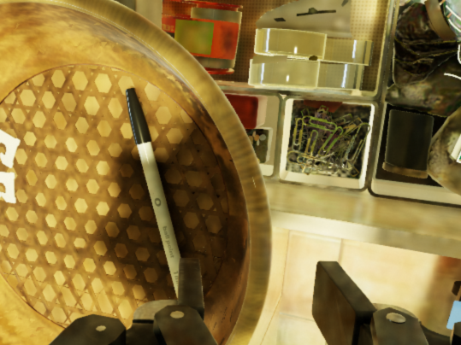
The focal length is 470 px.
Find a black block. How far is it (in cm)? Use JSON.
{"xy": [406, 125], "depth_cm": 37.5}
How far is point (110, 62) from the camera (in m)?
0.266
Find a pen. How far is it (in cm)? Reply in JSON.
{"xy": [155, 191], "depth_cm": 26.7}
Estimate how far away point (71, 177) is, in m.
0.293
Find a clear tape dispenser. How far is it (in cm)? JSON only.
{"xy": [285, 24], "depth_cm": 36.9}
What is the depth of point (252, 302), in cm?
21.9
